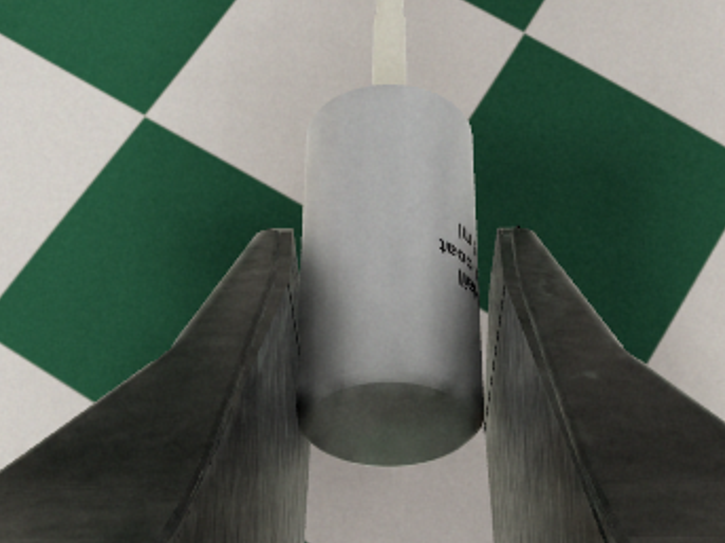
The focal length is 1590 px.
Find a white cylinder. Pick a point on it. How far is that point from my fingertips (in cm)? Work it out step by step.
Where the fingertips would meet: at (388, 211), depth ≈ 14.1 cm
White cylinder: at (411, 277), depth ≈ 13.2 cm
Ahead = object depth − fingertip depth = 13.2 − 14.1 = -0.9 cm
Right of the fingertips ≈ 0.2 cm
Down from the fingertips ≈ 0.5 cm
Total distance = √(ahead² + right² + down²) = √((-0.9)² + 0.2² + 0.5²) = 1.0 cm
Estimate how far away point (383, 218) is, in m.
0.136
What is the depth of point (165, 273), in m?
0.209
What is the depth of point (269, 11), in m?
0.221
